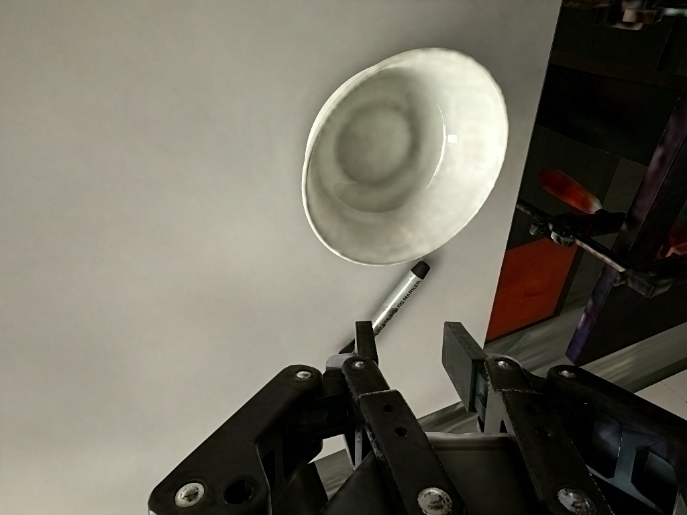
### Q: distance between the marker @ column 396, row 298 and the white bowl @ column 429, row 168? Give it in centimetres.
The distance from the marker @ column 396, row 298 to the white bowl @ column 429, row 168 is 13.3 cm.

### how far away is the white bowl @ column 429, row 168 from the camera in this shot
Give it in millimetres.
The depth of the white bowl @ column 429, row 168 is 257 mm.

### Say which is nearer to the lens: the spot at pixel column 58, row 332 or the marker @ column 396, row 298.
In this photo, of the spot at pixel column 58, row 332 and the marker @ column 396, row 298, the one closer to the camera is the spot at pixel column 58, row 332.

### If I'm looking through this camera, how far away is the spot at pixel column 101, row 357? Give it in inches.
The z-distance from the camera to the spot at pixel column 101, row 357 is 11.2 in.

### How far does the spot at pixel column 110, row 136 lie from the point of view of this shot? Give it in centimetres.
The estimated depth of the spot at pixel column 110, row 136 from the camera is 20.2 cm.

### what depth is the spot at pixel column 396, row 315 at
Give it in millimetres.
The depth of the spot at pixel column 396, row 315 is 379 mm.

